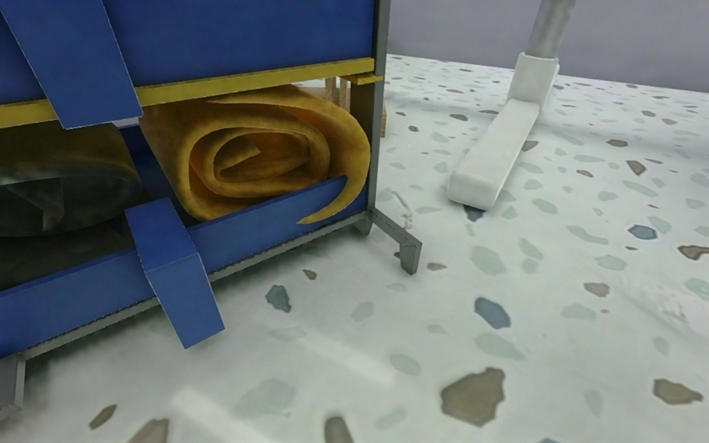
Does the shelf at [195, 89] appear deeper in the image than pixel [628, 323]? Reply YES or NO.
Answer: NO
Does pixel [46, 347] appear deeper in the image than pixel [513, 300]? Reply YES or NO.
Answer: NO
Does pixel [149, 218] appear deeper in the image than pixel [226, 108]? Reply YES or NO.
Answer: NO
